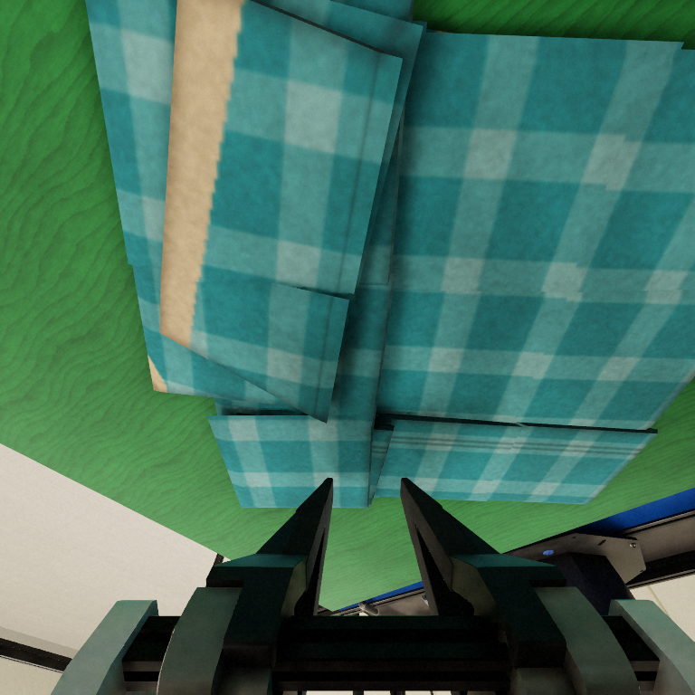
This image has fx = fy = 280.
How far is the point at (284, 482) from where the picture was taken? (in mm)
164 mm.
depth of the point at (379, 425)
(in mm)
147 mm.
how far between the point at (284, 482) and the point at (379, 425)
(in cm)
6.7 cm.
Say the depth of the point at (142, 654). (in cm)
6.9 cm.
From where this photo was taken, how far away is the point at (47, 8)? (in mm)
84 mm.
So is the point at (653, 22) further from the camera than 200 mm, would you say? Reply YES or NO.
NO.
